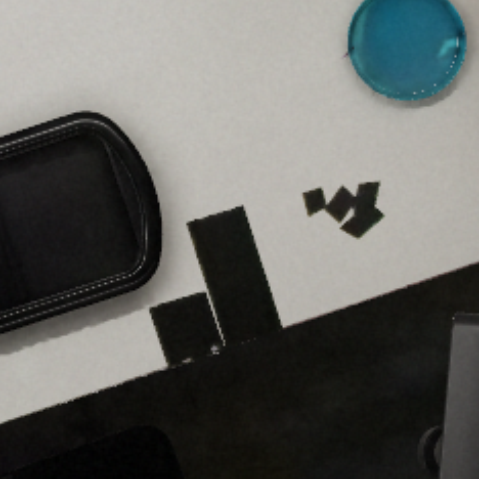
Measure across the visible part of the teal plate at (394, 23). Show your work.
Real size ≈ 9.8 cm
Edges: (347, 41), (466, 41)
Size in the image = 466 − 347 = 119 px
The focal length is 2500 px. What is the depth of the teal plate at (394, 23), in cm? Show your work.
Distance from the camera = focal length × real size ÷ size in the image = 2500 × 9.8 ÷ 119 = 205.9 cm
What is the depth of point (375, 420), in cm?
280.9
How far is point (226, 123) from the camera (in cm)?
208.4
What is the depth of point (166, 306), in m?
2.064
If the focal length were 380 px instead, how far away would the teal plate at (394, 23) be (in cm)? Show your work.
Distance from the camera = focal length × real size ÷ size in the image = 380 × 9.8 ÷ 119 = 31.3 cm
